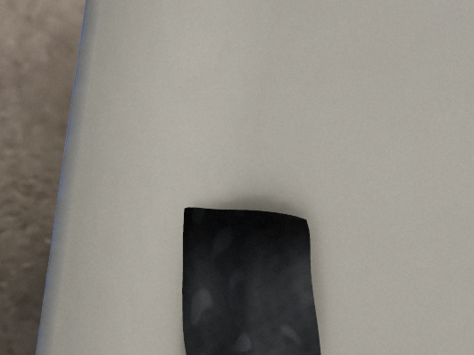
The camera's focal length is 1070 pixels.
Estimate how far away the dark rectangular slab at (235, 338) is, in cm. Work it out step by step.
True size ≈ 3.3 cm
Endpoints: (183, 343), (318, 332)
Size in the image = sqrt((318 - 183)^2 + (343 - 332)^2) = 135 px
Distance = focal length * true size / size in the image = 1070 * 3.3 / 135 = 26.2 cm
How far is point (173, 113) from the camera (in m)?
0.271
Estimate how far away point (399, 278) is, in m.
0.266
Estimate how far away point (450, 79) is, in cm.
27.2
